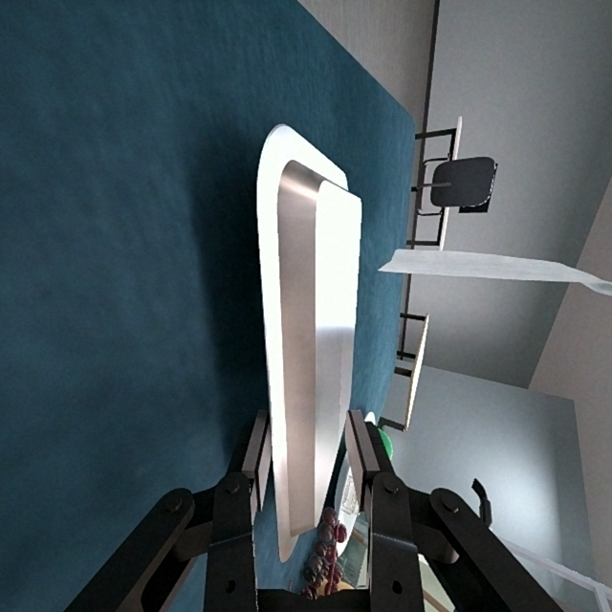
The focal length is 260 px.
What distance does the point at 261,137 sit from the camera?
0.136 metres

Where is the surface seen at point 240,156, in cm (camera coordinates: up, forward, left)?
(7.3, 12.5, 3.2)

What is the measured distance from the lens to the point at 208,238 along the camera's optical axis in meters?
0.116

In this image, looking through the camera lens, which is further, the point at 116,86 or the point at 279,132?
the point at 279,132

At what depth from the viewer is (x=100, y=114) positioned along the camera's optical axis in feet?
0.249

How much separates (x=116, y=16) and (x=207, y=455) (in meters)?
0.174

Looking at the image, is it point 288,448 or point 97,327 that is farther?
point 288,448

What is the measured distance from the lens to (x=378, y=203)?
1.167 feet

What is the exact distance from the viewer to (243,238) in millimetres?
135

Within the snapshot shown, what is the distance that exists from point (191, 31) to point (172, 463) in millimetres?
175

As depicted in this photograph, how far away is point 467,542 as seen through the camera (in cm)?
7.6

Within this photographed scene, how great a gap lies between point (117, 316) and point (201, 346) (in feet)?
0.131

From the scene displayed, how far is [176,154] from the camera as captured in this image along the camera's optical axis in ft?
0.320

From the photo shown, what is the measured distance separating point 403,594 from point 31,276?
0.123 meters

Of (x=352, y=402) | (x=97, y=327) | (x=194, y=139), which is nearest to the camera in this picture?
(x=97, y=327)

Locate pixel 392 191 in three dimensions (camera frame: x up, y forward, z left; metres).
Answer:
(0.187, 0.422, -0.142)

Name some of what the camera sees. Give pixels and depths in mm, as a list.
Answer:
- white rectangular sheet (515,265): 242 mm
- metal tray (294,199): 104 mm

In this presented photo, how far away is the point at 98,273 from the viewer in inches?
3.19
